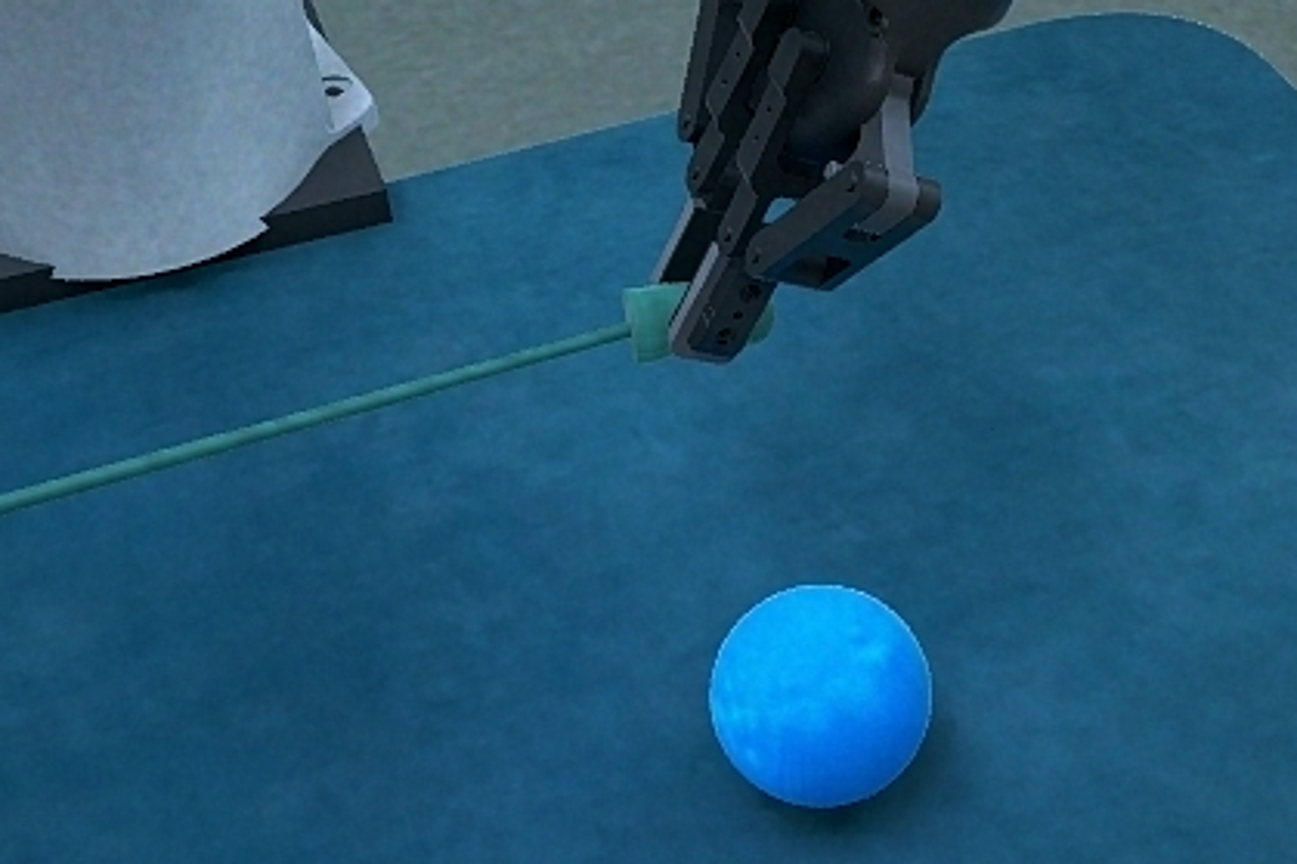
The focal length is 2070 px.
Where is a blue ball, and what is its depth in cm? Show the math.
Pixel: (821, 682)
Endpoints: (708, 696), (930, 696)
Apparent size = 930 − 708 = 222 px
True size ≈ 6.2 cm
Depth = focal length × true size / apparent size = 2070 × 6.2 / 222 = 57.8 cm
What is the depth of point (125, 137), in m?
0.736
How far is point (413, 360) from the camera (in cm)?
74.6
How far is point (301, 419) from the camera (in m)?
0.584
